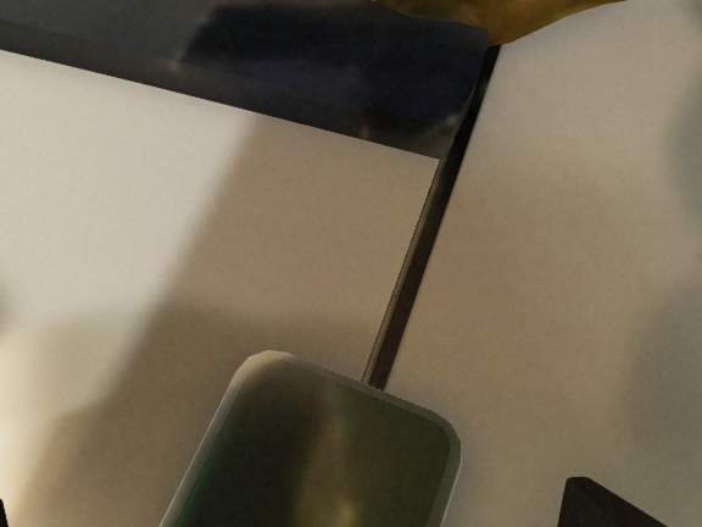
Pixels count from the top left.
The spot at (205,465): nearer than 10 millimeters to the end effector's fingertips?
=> nope
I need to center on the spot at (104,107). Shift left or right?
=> left
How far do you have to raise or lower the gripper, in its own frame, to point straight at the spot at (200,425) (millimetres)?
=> down 16 millimeters
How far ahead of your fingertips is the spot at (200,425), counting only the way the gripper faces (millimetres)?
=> 44 millimeters
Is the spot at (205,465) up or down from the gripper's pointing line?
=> down
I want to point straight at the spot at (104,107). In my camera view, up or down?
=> up
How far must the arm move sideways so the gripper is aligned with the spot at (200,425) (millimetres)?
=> left 18 millimeters
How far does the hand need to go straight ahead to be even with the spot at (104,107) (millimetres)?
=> 116 millimeters
